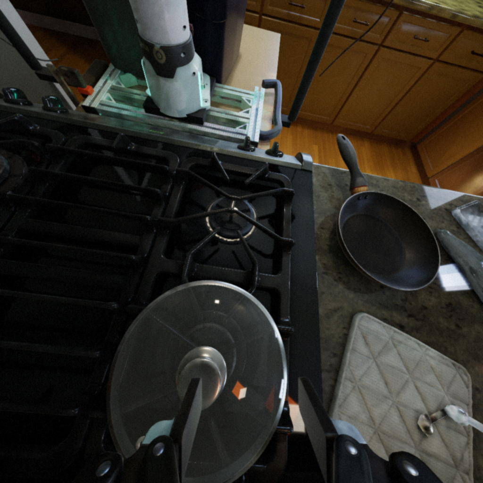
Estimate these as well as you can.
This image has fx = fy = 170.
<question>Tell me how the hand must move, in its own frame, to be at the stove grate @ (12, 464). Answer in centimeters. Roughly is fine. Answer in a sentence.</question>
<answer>In the gripper frame, the offset from the fingertips to the stove grate @ (12, 464) is 24 cm left, 12 cm down and 6 cm forward.</answer>
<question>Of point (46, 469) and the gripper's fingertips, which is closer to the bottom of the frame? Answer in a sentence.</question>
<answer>Point (46, 469) is nearer the bottom of the frame than the gripper's fingertips.</answer>
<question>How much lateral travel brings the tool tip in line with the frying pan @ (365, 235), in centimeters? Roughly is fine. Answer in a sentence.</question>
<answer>The TCP must translate sideways to align with the frying pan @ (365, 235), by 26 cm right.</answer>
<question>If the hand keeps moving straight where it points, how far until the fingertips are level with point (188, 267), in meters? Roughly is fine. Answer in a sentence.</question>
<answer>Only counting the approach direction, point (188, 267) is forward of the fingertip plane by 0.12 m.</answer>
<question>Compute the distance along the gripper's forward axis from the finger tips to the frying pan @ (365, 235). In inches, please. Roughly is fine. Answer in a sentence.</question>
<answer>Projected onto the approach axis, the distance from the fingertips to the frying pan @ (365, 235) comes to 9 in.</answer>
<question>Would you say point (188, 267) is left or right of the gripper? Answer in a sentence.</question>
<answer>Point (188, 267) is positioned to the gripper's left.</answer>
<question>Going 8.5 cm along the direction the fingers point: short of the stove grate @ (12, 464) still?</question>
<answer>No.</answer>
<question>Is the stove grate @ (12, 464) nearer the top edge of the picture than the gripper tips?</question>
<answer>No.</answer>
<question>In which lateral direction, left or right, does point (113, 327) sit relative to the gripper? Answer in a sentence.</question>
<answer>Point (113, 327) is positioned to the gripper's left.</answer>
